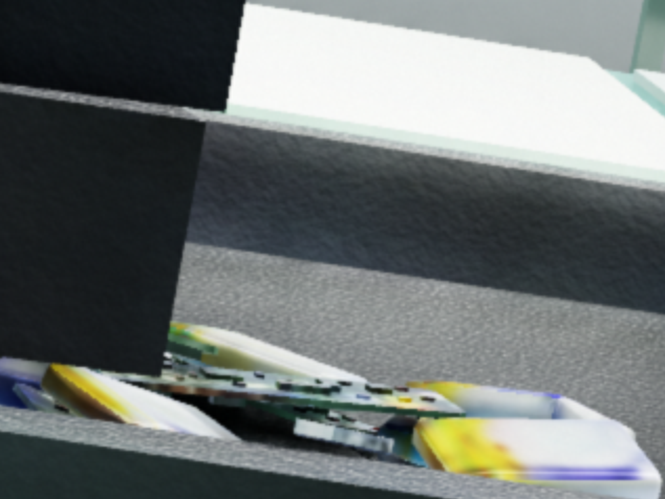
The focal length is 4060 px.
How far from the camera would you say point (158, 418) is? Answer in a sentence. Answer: From the lens, point (158, 418) is about 53.1 centimetres away.
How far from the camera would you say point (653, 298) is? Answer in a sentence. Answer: From the lens, point (653, 298) is about 75.5 centimetres away.
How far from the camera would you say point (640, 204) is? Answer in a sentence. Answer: From the lens, point (640, 204) is about 75.1 centimetres away.
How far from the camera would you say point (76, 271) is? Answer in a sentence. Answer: From the lens, point (76, 271) is about 49.7 centimetres away.
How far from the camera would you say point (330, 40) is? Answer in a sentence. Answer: From the lens, point (330, 40) is about 138.3 centimetres away.
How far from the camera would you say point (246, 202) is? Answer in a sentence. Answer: From the lens, point (246, 202) is about 73.9 centimetres away.
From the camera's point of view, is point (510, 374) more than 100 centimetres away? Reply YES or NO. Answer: NO.
